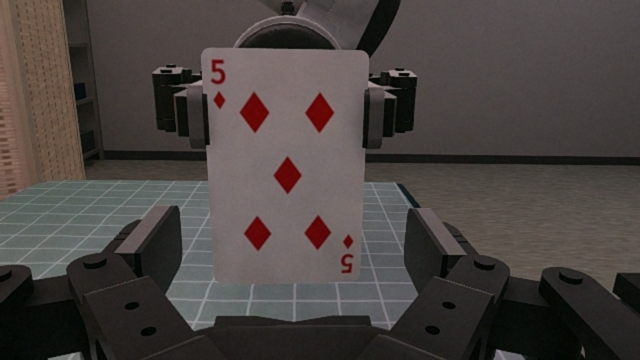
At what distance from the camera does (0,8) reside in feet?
2.702

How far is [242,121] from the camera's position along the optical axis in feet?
0.488

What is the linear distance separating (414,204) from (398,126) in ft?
1.939

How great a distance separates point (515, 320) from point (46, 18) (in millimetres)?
1298

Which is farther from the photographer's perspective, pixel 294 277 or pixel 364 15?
pixel 364 15

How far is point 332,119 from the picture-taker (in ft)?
0.497

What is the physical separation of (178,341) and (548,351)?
3.33 inches

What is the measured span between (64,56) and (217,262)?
1.350 m

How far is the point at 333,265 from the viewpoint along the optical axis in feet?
0.547

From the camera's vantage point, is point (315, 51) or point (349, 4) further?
point (349, 4)

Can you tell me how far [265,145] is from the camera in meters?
0.152

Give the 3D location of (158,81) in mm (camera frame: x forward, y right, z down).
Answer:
(187, -68, -42)

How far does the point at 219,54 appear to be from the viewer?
0.467ft

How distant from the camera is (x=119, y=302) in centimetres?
8.0

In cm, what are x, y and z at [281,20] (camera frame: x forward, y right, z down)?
(30.2, -2.6, -10.9)

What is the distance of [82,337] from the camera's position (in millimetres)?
101

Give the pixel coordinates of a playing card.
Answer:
[290,185]

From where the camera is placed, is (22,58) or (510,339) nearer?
(510,339)
